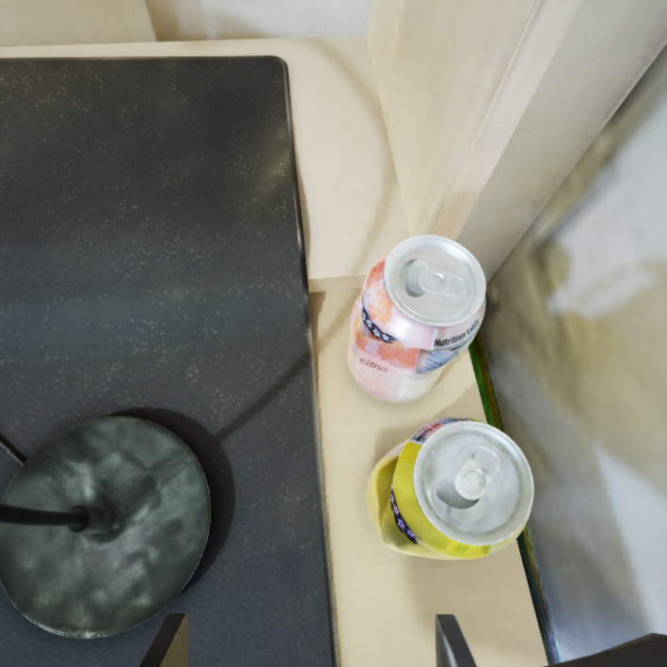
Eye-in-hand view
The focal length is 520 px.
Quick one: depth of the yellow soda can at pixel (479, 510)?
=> The camera depth at the yellow soda can at pixel (479, 510) is 301 millimetres.
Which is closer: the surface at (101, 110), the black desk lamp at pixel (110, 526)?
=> Out of the surface at (101, 110) and the black desk lamp at pixel (110, 526), closest to the camera is the black desk lamp at pixel (110, 526).
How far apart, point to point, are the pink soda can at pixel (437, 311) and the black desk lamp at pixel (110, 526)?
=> The direct distance between the pink soda can at pixel (437, 311) and the black desk lamp at pixel (110, 526) works out to 220 millimetres.
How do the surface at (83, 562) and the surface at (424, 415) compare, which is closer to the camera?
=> Of the surface at (83, 562) and the surface at (424, 415), the shallower in depth is the surface at (83, 562).
